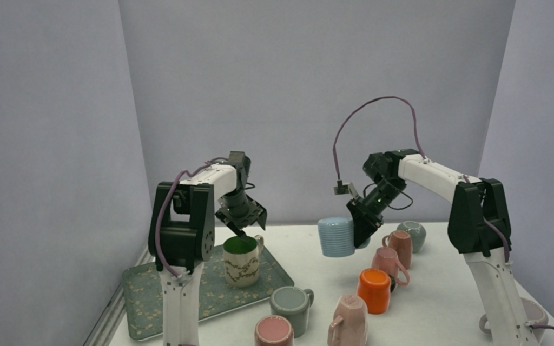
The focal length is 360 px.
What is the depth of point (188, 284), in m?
0.569
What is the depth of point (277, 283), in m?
1.043
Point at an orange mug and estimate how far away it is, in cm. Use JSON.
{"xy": [372, 294], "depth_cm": 91.0}
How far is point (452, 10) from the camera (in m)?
1.119
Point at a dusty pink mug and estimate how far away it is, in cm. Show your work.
Position in the image: (352, 327)
Endpoints: (332, 319), (367, 319)
Size in pixels = 367 - 332 = 35 px
True size ~ 8.0 cm
Distance from the camera = focal length * true size / size in pixels = 360 * 8.0 / 35 = 82.3 cm
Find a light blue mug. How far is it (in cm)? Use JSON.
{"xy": [332, 232], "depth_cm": 92.2}
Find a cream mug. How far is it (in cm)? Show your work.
Position in the image: (247, 268)
Endpoints: (224, 262), (258, 260)
Size in pixels = sqrt((258 - 224)**2 + (262 - 260)**2) = 34 px
True size ~ 9.9 cm
Distance from the camera = focal length * true size / size in pixels = 360 * 9.9 / 34 = 104.8 cm
